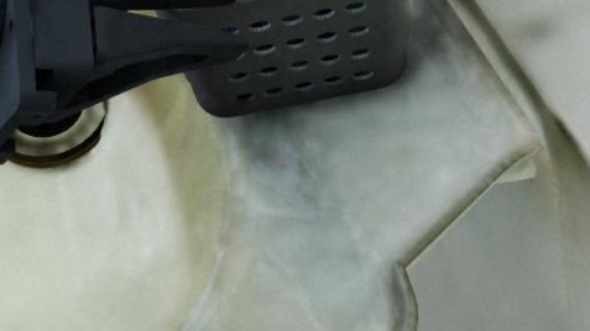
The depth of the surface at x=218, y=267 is 41.0 inches.
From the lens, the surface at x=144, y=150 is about 47.0 inches away.
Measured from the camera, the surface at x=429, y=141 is 41.1 inches away.
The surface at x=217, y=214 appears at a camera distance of 43.4 inches.
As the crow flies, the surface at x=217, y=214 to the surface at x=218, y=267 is 2.6 inches.
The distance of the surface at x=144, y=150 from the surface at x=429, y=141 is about 7.9 inches.
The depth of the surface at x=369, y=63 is 40.2 inches.
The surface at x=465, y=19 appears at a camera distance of 41.9 inches.
